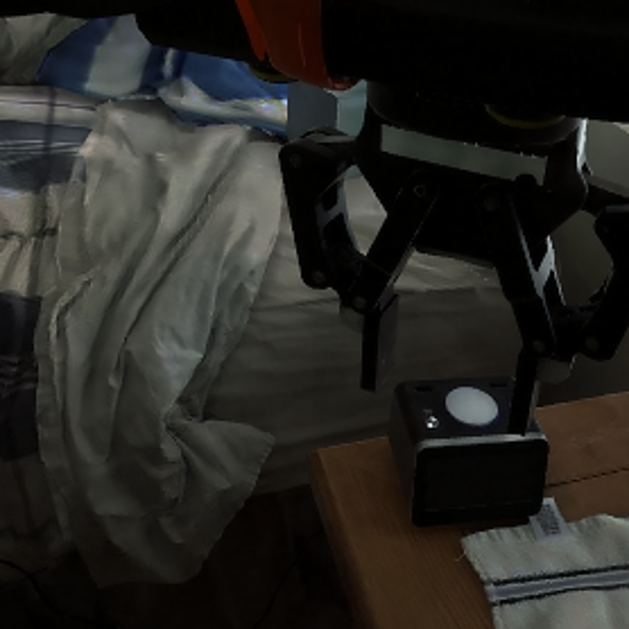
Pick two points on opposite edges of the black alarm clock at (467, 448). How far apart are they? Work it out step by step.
True size ≈ 11.1 cm
Endpoints: (394, 456), (547, 440)
Apparent size = sqrt((547 - 394)^2 + (456 - 440)^2) = 154 px
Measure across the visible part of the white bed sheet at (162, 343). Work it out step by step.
True size ≈ 18.9 cm
Endpoints: (34, 339), (234, 346)
Apparent size = sqrt((234 - 34)^2 + (346 - 339)^2) = 200 px
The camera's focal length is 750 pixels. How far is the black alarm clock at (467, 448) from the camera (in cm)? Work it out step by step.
Depth = focal length * true size / apparent size = 750 * 11.1 / 154 = 54.1 cm
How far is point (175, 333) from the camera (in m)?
0.707
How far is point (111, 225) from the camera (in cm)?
76.8
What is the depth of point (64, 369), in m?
0.673
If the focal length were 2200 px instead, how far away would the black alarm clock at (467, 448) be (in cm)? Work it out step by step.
Depth = focal length * true size / apparent size = 2200 * 11.1 / 154 = 158.6 cm
